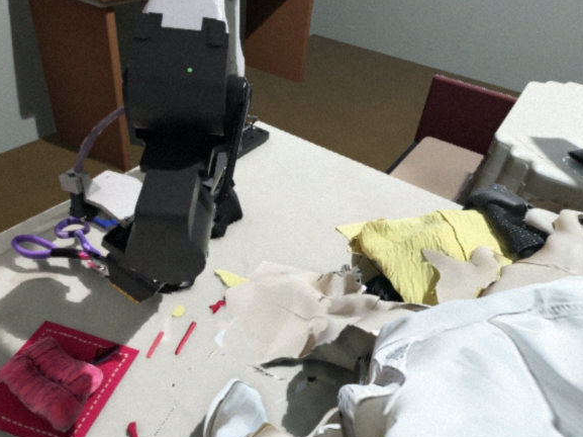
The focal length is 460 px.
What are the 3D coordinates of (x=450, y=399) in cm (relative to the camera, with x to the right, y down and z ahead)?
(8.6, 9.8, 25.4)

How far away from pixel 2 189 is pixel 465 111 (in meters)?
1.770

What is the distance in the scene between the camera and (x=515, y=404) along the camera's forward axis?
0.260 meters

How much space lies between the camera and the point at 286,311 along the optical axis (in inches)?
20.05

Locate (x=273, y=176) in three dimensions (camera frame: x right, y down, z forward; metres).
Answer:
(-0.030, -0.068, 0.737)

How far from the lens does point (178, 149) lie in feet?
1.115

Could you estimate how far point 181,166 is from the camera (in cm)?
32.7

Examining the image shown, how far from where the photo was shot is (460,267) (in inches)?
18.37

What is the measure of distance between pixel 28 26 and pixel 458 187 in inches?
72.09

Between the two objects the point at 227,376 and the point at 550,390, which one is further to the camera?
the point at 227,376

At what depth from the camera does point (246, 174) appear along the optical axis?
2.406 ft

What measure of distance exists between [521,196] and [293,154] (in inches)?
21.32

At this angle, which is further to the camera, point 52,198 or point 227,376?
point 52,198

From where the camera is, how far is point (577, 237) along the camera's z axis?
1.528 feet

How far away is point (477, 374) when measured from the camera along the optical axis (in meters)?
0.271

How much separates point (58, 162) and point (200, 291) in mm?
1776

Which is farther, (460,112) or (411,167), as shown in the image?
(460,112)
